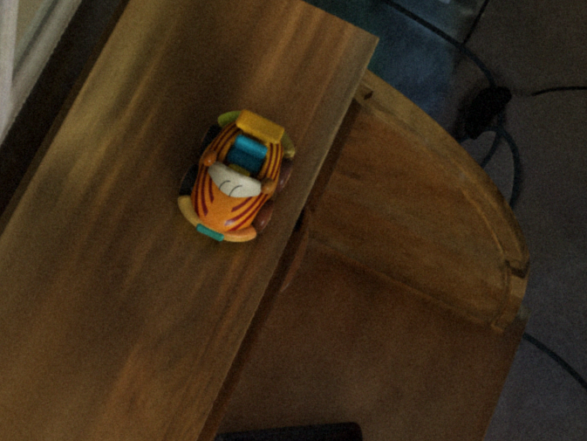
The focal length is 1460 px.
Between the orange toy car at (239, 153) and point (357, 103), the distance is 0.7 feet.
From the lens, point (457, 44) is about 9.2 feet away.
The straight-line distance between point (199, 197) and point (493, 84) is 5.3 feet.
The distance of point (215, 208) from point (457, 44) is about 5.3 feet.
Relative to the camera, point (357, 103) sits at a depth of 4.8 feet.
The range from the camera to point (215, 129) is 4.3 feet.
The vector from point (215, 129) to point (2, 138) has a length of 0.7 feet.
